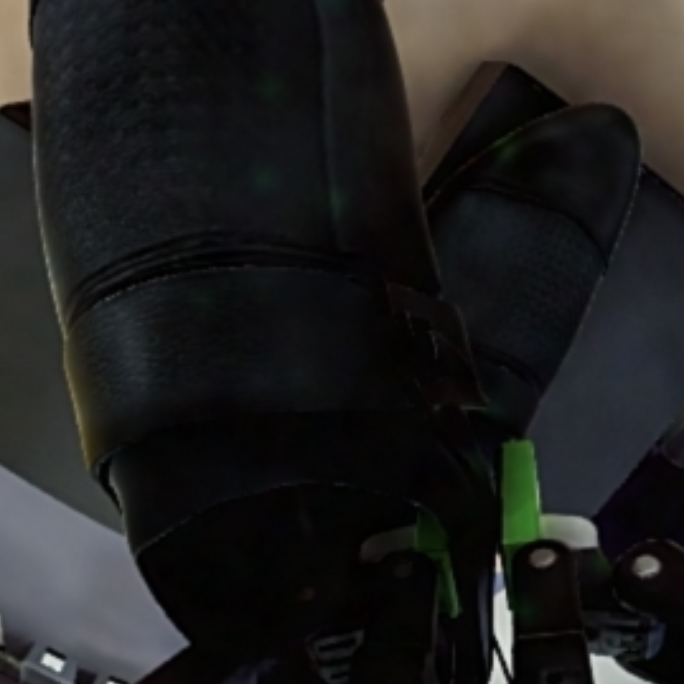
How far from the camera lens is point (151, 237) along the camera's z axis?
0.098 m

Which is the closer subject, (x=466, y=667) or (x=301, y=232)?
(x=301, y=232)

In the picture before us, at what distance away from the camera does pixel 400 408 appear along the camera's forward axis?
10.1cm

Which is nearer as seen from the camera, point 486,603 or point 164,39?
point 164,39

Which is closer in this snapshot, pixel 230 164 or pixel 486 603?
pixel 230 164

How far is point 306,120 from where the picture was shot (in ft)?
0.368

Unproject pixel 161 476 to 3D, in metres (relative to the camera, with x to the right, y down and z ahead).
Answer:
(-0.027, 0.020, 0.089)

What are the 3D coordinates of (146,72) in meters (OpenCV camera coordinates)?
(-0.038, -0.048, 0.105)

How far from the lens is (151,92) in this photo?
0.105 metres

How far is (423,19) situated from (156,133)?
10.89 inches

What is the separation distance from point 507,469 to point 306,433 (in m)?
0.065

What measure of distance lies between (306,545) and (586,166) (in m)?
0.203

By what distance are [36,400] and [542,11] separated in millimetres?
416

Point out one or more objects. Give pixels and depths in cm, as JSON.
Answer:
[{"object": "black shoe", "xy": [230, 118], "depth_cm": 10.6}]

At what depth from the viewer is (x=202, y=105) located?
0.105 meters

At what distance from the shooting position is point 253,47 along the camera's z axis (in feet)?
0.364

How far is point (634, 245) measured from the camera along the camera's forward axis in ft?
1.012

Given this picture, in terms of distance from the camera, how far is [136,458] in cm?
9.4
